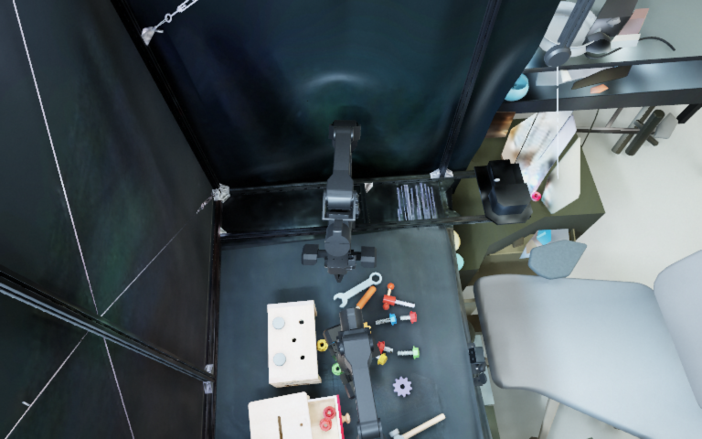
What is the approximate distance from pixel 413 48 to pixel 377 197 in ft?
1.932

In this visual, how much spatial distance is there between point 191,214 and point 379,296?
59.8 centimetres

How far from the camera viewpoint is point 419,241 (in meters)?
1.493

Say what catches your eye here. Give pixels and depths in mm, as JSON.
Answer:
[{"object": "wrench", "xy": [361, 286], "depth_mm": 1419}, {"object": "wooden toy", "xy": [305, 371], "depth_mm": 1199}, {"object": "hammer", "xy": [392, 433], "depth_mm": 1227}]

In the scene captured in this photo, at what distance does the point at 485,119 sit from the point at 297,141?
60.0 cm

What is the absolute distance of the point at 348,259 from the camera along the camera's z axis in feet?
3.582

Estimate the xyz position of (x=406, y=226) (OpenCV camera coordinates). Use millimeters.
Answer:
(178, 22, 1501)

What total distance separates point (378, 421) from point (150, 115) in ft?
2.705

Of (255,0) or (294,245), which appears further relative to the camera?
(294,245)

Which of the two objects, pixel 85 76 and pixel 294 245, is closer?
pixel 85 76

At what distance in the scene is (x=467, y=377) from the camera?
1.312 m

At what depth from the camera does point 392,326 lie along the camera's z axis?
4.516 feet

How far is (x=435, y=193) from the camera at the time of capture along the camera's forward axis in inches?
61.88

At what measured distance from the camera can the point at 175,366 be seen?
1.027 meters

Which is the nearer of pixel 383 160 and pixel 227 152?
pixel 227 152

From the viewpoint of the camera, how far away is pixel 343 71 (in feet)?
3.830

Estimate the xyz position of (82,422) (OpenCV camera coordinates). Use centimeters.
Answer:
(-39.5, 29.8, 68.6)

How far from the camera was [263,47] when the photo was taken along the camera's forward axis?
3.390ft
